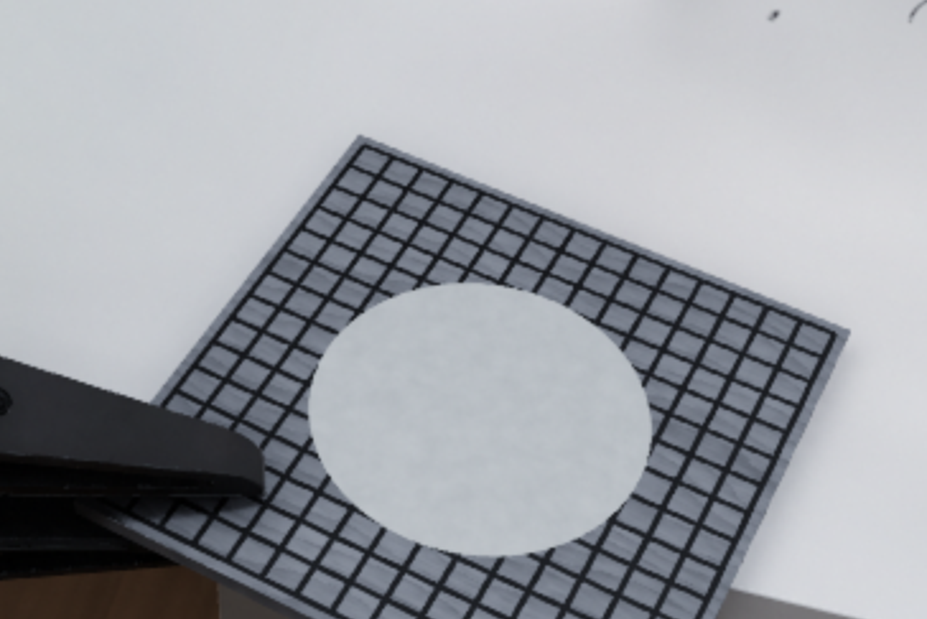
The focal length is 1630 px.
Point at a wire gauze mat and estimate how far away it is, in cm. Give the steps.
Pixel: (515, 416)
Edges: (227, 304), (743, 560)
Apparent size = √((743 − 227)² + (560 − 304)²) = 576 px
True size ≈ 12.5 cm
Distance = focal length × true size / apparent size = 1630 × 12.5 / 576 = 35.4 cm
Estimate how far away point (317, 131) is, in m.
0.41
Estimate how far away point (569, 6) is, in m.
0.44
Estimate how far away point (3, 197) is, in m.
0.40
